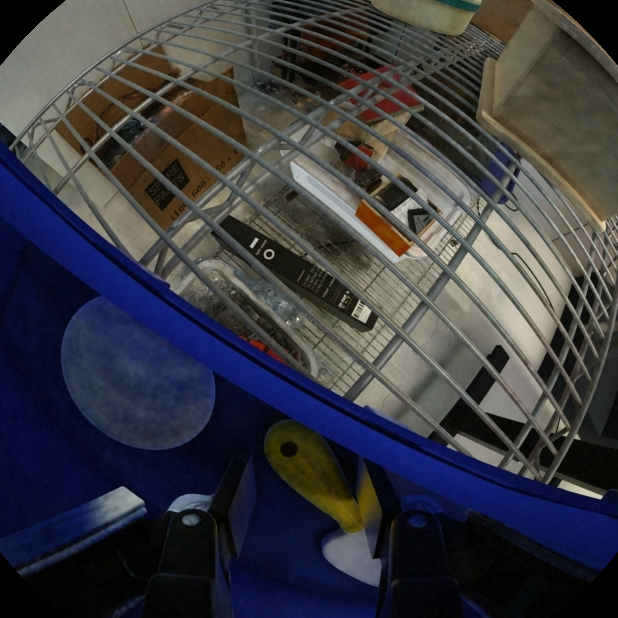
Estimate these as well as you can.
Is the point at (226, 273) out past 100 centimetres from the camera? No
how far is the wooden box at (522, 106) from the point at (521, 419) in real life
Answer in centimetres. 117.8 centimetres
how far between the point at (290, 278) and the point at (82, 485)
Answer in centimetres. 54.0 centimetres
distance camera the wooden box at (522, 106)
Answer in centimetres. 10.2 centimetres
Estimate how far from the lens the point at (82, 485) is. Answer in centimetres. 7.0 centimetres
